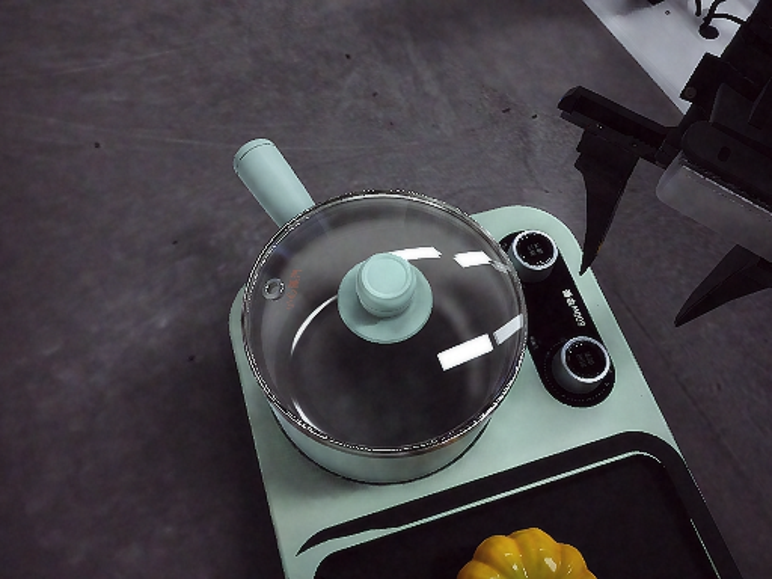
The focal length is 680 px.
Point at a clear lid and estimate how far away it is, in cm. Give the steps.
Pixel: (359, 346)
Opposite edges: (241, 321), (526, 321)
Apparent span = 526 - 241 = 285 px
True span ~ 15.5 cm
Depth = focal length * true span / apparent span = 680 * 15.5 / 285 = 37.0 cm
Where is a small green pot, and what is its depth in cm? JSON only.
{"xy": [391, 463], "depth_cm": 36.2}
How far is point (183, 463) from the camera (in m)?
0.479
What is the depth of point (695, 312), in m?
0.380
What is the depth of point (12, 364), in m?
0.507
